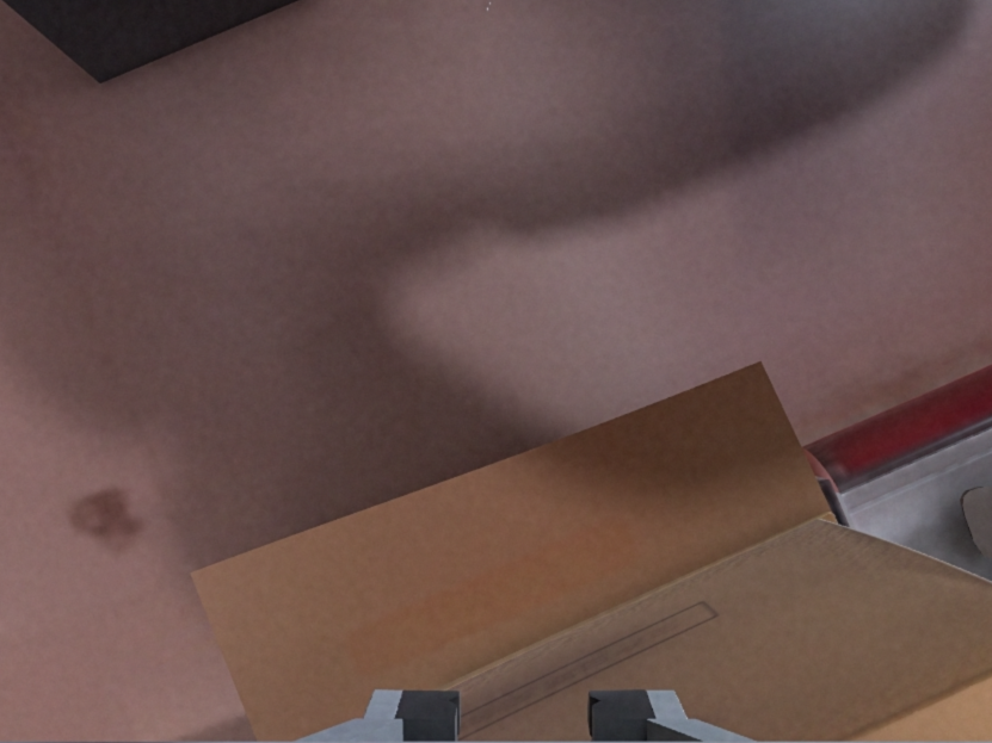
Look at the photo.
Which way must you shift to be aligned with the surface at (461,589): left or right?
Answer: Left.
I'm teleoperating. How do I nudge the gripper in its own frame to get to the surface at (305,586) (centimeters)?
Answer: 9.1 centimeters to the left / 4.1 centimeters down / 28.0 centimeters forward.
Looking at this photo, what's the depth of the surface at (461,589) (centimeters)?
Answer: 47.9 centimeters.
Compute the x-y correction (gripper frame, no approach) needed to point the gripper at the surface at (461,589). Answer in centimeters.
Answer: 2.5 centimeters to the left / 4.3 centimeters down.
